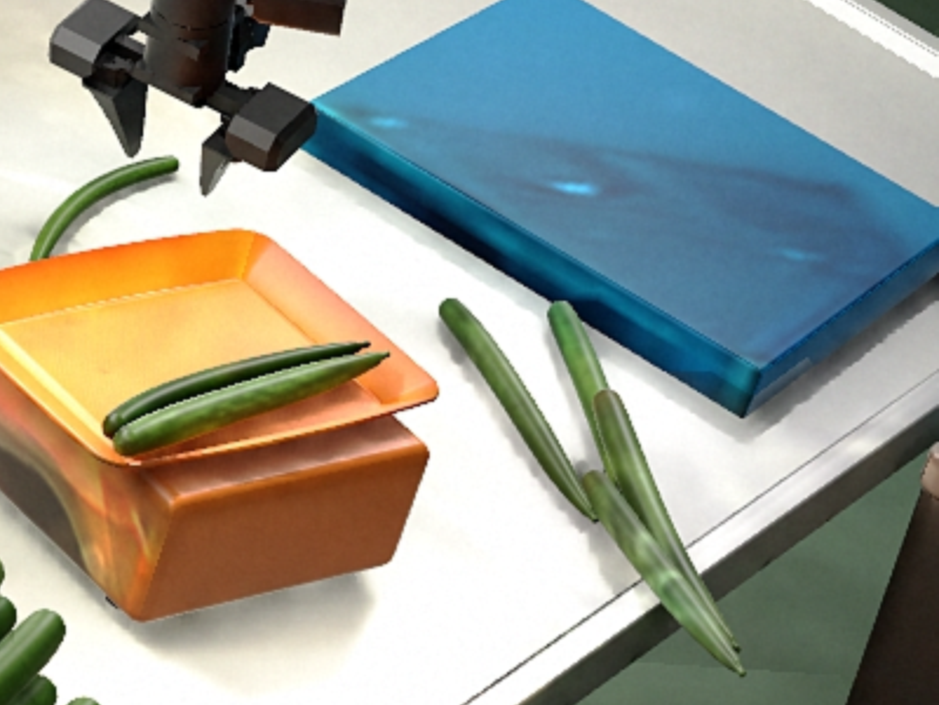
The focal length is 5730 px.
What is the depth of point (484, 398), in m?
4.035
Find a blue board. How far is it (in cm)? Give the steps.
Position in the image: (742, 259)
Edges: (406, 50), (865, 328)
Size in the image = sqrt((865 - 406)^2 + (328 - 50)^2) = 537 px
Actual size ≈ 41.2 cm
Depth = focal length * actual size / size in the image = 5730 * 41.2 / 537 = 439.6 cm
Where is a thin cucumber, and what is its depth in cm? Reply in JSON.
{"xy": [71, 207], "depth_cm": 405.8}
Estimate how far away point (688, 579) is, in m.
3.857
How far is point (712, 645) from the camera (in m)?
3.776
